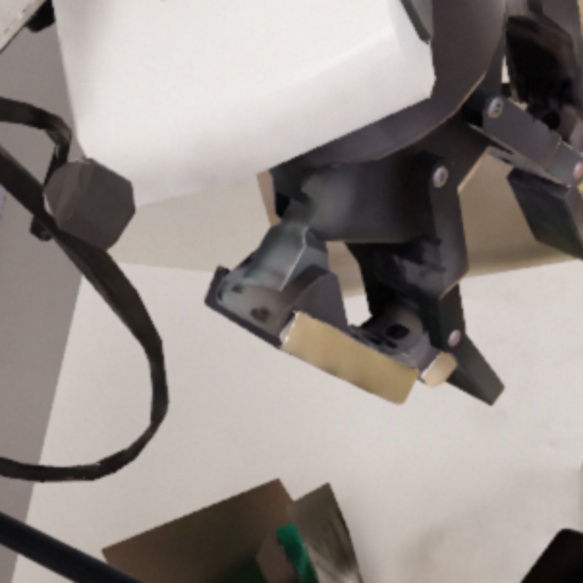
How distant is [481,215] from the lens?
0.778 m

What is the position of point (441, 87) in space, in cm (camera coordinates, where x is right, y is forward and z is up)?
(3.3, 29.6, 4.5)

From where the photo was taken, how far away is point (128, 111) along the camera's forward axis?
0.757ft

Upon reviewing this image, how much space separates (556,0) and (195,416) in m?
1.322

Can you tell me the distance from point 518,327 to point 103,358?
0.510m

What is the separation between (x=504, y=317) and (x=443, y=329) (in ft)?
4.252

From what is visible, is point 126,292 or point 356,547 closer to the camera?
point 126,292

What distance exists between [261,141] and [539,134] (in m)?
0.146

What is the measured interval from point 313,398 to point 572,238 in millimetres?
1234

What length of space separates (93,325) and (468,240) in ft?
3.140

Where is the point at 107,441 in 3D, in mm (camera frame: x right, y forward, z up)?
(-221, 1645, -178)

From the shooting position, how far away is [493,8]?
303 mm

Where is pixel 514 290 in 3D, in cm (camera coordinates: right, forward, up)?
(27.3, 165.3, 0.1)

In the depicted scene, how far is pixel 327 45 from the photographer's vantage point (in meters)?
0.218

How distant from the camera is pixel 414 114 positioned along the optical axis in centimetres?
29.8

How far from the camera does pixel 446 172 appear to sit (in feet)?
1.090

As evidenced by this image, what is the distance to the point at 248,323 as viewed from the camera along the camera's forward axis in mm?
334

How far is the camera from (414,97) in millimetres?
225

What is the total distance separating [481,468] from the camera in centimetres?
158.4
